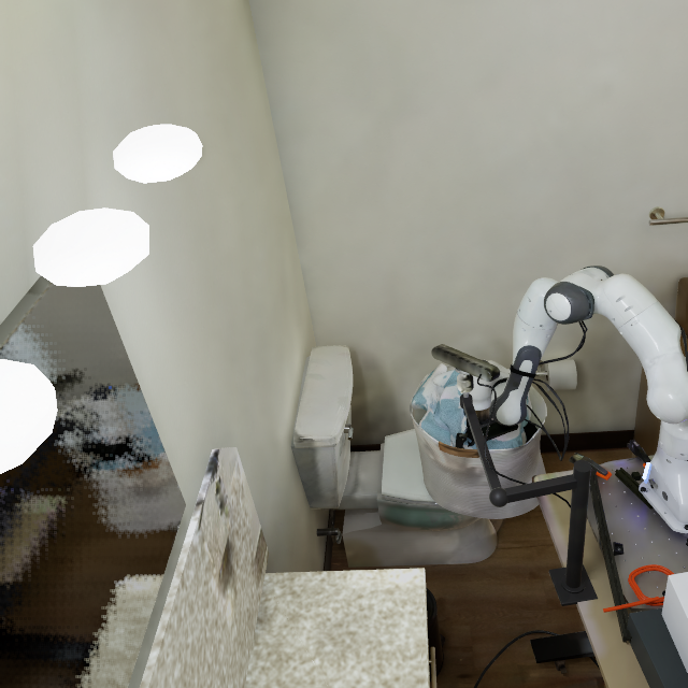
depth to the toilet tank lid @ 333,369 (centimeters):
243
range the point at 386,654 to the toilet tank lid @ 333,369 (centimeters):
109
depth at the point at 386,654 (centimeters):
152
